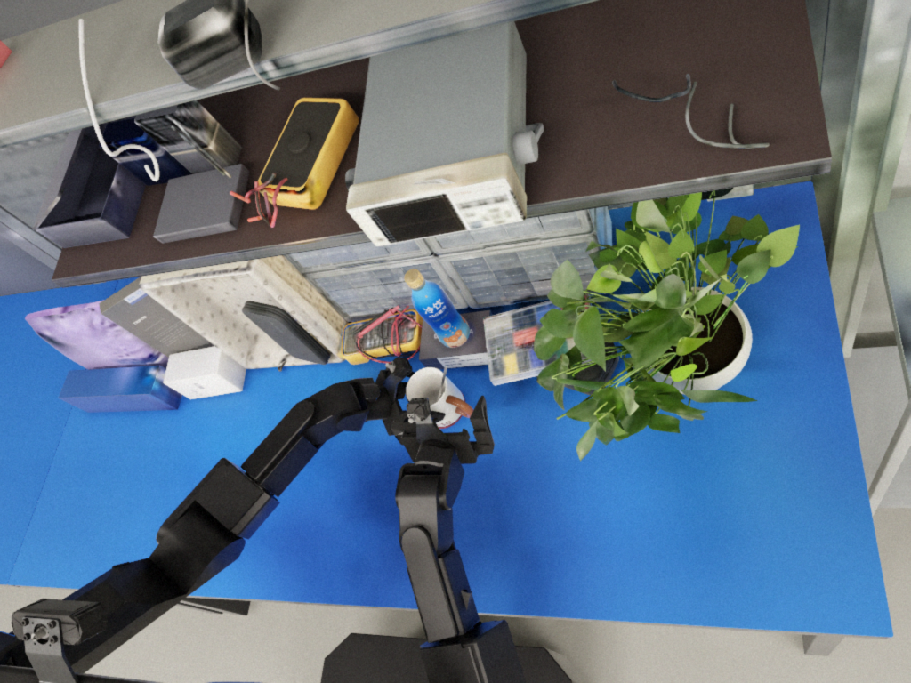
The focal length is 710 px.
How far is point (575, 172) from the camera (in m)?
0.90
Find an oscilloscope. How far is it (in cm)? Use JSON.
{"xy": [453, 89], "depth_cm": 90.1}
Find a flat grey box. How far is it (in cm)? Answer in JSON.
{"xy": [201, 191], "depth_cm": 111.3}
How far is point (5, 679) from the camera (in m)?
0.75
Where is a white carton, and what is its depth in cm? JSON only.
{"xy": [205, 373], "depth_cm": 147.1}
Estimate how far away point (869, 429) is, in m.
1.65
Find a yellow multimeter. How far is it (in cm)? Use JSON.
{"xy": [399, 339], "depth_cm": 139.7}
